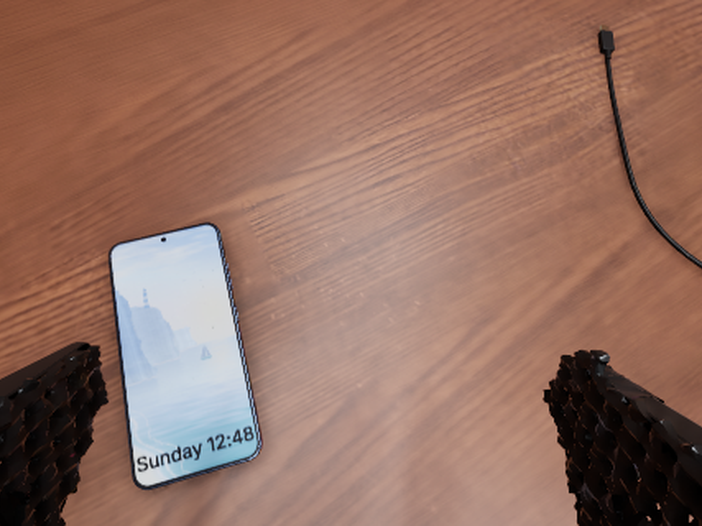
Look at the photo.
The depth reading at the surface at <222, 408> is 10.9 in.
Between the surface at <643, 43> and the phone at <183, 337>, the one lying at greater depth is the surface at <643, 43>.
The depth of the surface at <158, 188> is 13.1 in.
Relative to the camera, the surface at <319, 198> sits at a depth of 13.3 in.
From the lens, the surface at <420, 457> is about 11.1 in away.
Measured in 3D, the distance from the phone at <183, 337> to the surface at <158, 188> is 4.6 in.
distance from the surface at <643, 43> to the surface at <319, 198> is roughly 13.0 in
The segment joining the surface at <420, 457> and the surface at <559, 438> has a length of 7.9 in.
